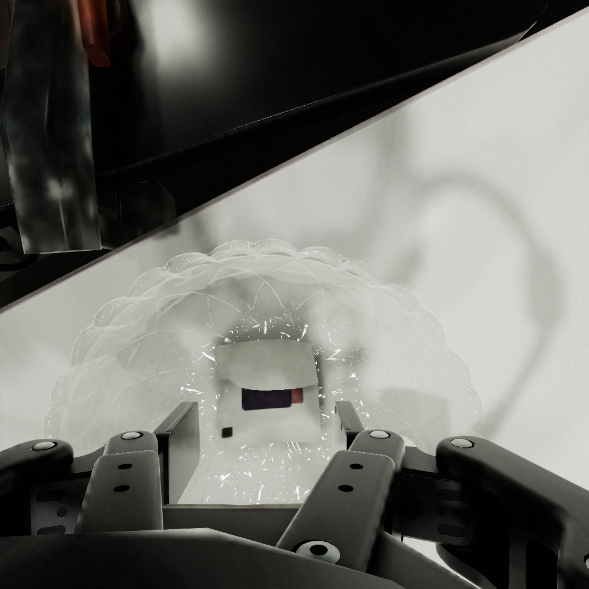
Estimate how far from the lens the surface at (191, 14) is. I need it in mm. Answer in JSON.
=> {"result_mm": 166}
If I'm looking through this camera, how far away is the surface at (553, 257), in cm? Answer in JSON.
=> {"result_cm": 17.5}
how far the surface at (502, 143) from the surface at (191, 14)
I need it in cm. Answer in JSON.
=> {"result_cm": 13.0}
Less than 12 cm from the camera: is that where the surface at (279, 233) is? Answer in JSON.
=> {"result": false}
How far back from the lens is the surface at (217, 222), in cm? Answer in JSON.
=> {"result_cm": 17.5}
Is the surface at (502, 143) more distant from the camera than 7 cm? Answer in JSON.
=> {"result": true}
